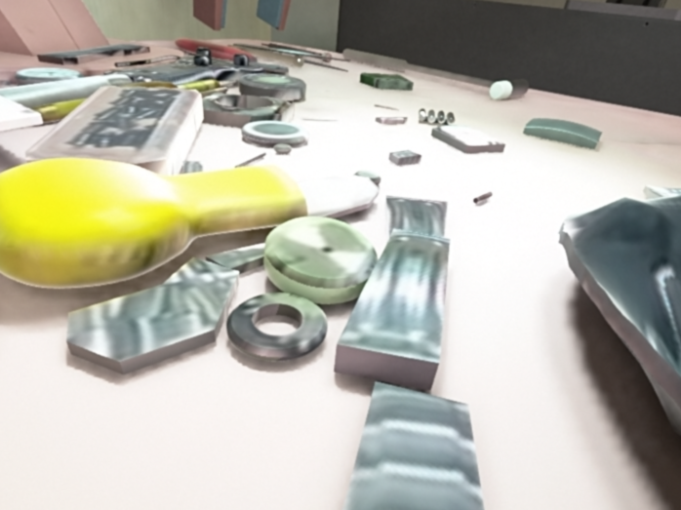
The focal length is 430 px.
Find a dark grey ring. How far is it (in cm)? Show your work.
Location: (236, 326)
Opposite edges: (226, 327), (327, 327)
Apparent span = 327 - 226 = 101 px
Real span ≈ 1.6 cm
Depth = focal length × real span / apparent span = 430 × 1.6 / 101 = 6.8 cm
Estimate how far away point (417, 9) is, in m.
0.511
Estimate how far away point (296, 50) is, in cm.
33.5
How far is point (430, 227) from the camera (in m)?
0.098
